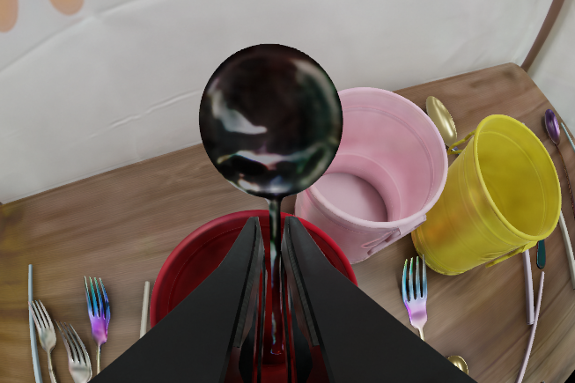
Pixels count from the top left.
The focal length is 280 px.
Teleop check — nudging the hand 40 mm forward, would it still be short of the yellow utensil holder seen at 491,180?
Options: No | Yes
Yes
For the TCP to reach the cream chopstick seen at 560,220, what translation is needed in the TCP frame?
Options: left by 367 mm, down by 92 mm and forward by 61 mm | left by 367 mm, up by 92 mm and forward by 61 mm | right by 367 mm, down by 92 mm and forward by 61 mm | right by 367 mm, up by 92 mm and forward by 61 mm
right by 367 mm, down by 92 mm and forward by 61 mm
Give the straight-line distance between the rainbow fork seen at 99,323 and the tool tip.
Options: 425 mm | 208 mm
208 mm
How far does the yellow utensil holder seen at 491,180 sit to either side of the jaws?
Options: left by 207 mm | right by 207 mm
right by 207 mm
